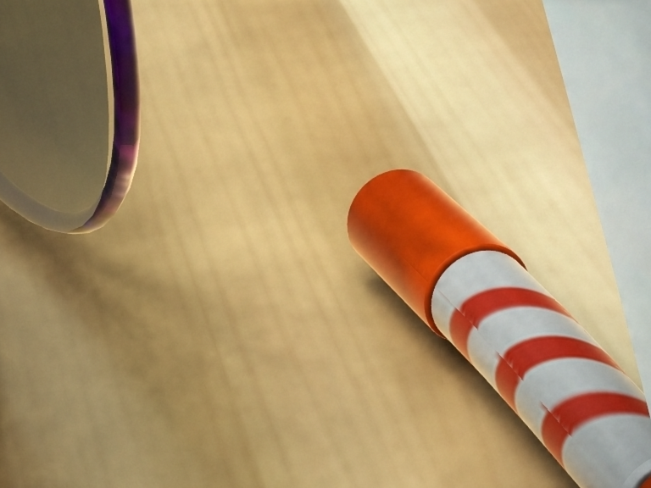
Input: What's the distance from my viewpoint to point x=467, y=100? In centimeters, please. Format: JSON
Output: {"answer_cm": 55.3}
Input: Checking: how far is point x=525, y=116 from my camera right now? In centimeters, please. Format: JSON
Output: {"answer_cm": 53.9}
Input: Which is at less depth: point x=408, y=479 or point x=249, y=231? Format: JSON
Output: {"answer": "point x=408, y=479"}
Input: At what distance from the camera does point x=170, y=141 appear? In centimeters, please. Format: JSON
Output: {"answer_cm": 57.5}
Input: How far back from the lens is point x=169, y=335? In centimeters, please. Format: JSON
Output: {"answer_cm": 49.4}
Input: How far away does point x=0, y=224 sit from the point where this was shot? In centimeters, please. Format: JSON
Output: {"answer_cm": 56.0}
